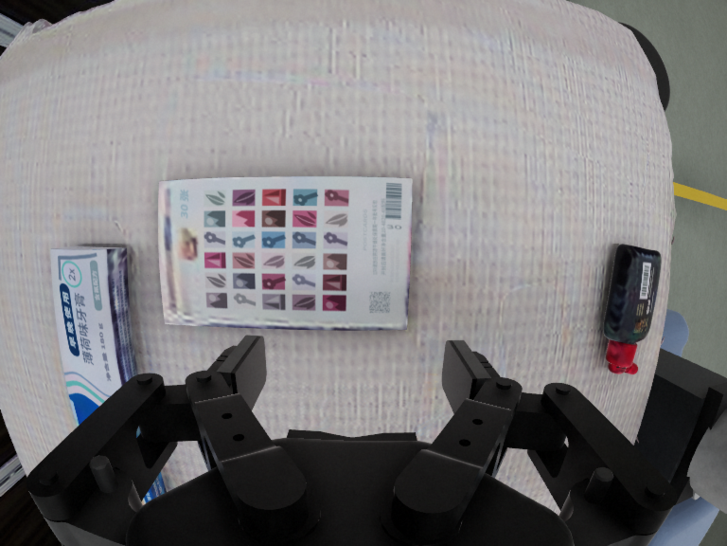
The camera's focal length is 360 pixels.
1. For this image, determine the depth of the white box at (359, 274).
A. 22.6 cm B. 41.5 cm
A
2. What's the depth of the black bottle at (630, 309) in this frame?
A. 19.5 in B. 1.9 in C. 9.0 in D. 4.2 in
C
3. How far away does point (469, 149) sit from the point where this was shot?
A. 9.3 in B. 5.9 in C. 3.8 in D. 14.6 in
A
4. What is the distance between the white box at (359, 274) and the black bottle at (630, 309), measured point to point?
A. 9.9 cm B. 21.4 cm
B
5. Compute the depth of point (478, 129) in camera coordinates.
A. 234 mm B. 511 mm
A
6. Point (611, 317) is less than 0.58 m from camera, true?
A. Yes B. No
A
